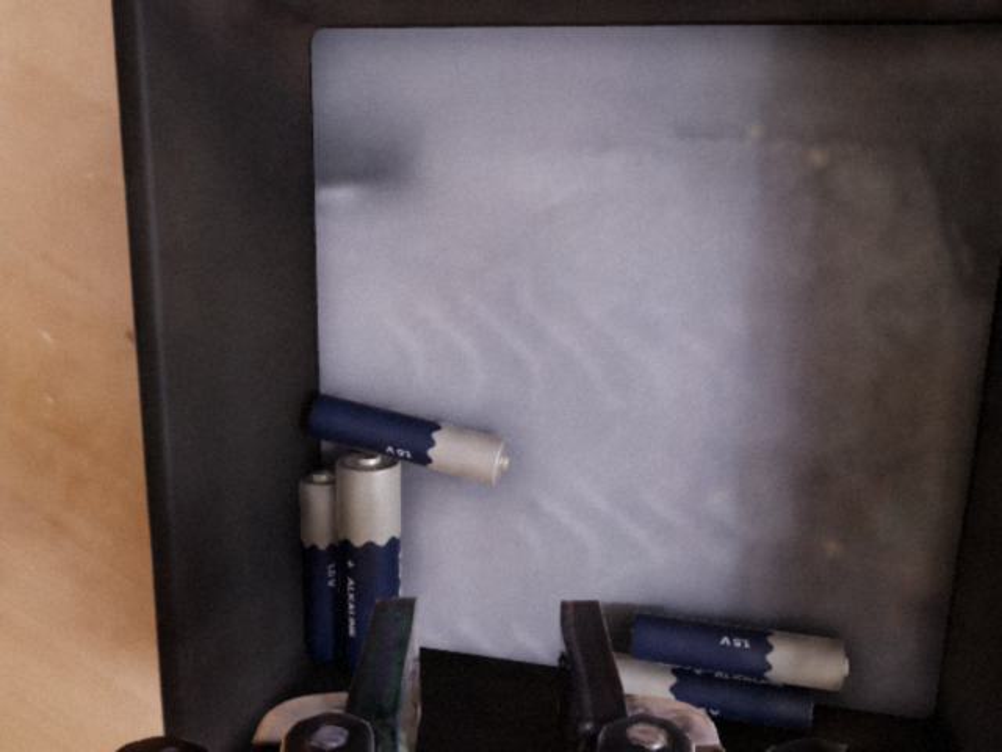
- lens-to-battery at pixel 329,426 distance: 206 mm
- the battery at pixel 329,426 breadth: 10 mm
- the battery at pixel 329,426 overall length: 45 mm
